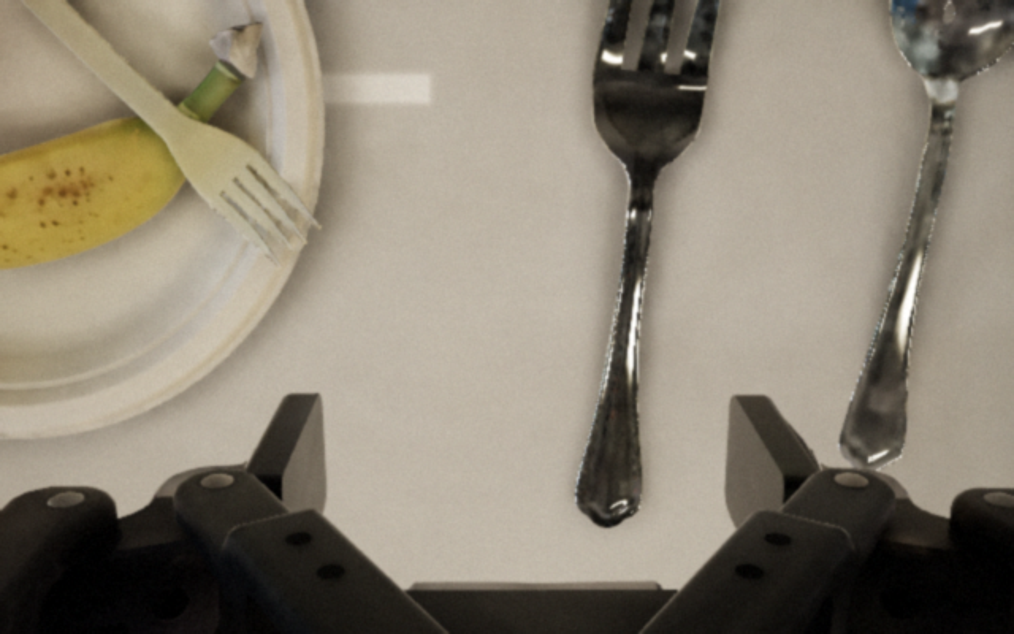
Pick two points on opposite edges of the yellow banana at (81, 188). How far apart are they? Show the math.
Actual size: about 3.9 cm
Endpoints: (65, 136), (100, 245)
Size in pixels = sqrt((100 - 65)^2 + (245 - 136)^2) = 114 px
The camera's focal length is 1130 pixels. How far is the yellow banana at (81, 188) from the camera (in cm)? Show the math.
Depth = focal length * actual size / size in pixels = 1130 * 3.9 / 114 = 38.7 cm
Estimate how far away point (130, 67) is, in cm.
38.3
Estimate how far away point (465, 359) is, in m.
0.419
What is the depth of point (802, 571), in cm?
12.2
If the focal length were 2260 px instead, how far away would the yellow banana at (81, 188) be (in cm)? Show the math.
Depth = focal length * actual size / size in pixels = 2260 * 3.9 / 114 = 77.3 cm
